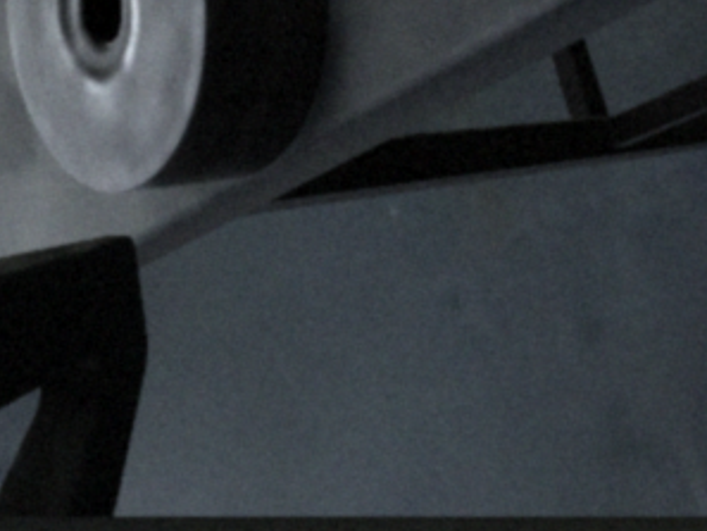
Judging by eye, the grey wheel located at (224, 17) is 27.8 cm from the camera.
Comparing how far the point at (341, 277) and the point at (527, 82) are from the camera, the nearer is the point at (527, 82).
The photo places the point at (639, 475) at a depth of 92.7 cm.
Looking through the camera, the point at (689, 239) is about 85.9 cm away.
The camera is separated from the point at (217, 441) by 136.0 cm.
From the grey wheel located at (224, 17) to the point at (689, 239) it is 64.9 cm.
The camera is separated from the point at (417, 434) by 111.1 cm.
